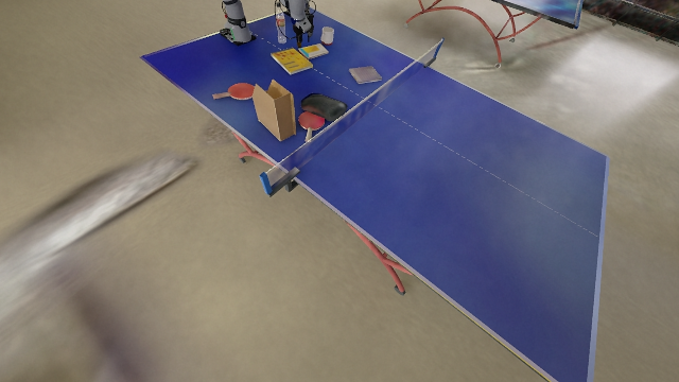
### The brown cardboard magazine file near 274,108 and the black case near 318,102: distance? Report lengths in m. Roughly is fine. Number only.
0.4

### The table tennis paddle near 247,94 and the grey book near 367,76: distance? Report lengths in m. Roughly is fine. Number only.
0.8

### The spot at pixel 440,197 and the yellow book near 296,61: distance? Report lengths in m. Roughly is fine. Number only.
1.3

### The spot at pixel 294,7 and the spot at pixel 315,22: distance? Report lengths in m. Roughly is fine. Number only.
0.8

